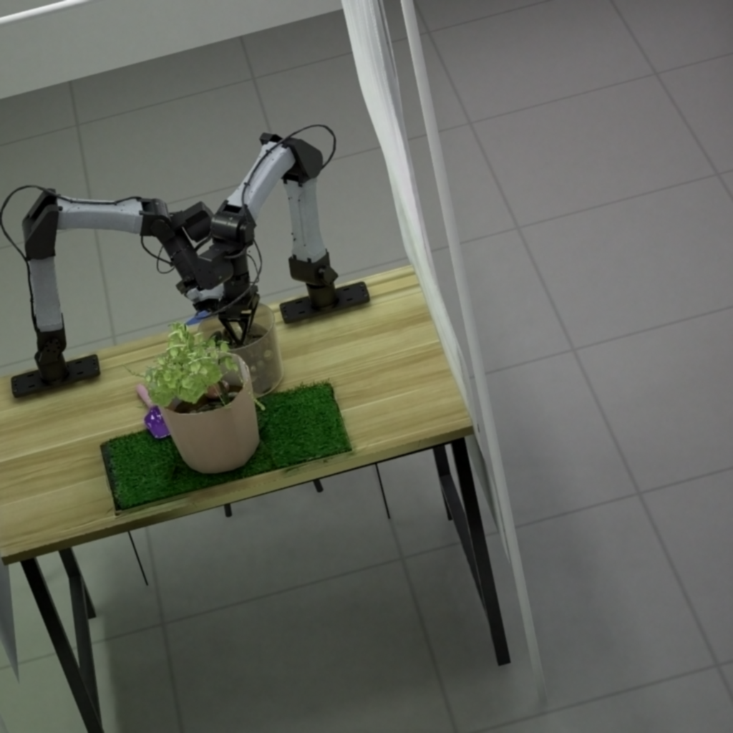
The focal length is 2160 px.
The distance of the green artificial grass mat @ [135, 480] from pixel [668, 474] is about 1.47 m.
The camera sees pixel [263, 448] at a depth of 4.49 m.
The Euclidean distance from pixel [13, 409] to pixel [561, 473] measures 1.41 m.
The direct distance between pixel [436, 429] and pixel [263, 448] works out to 0.36 m.
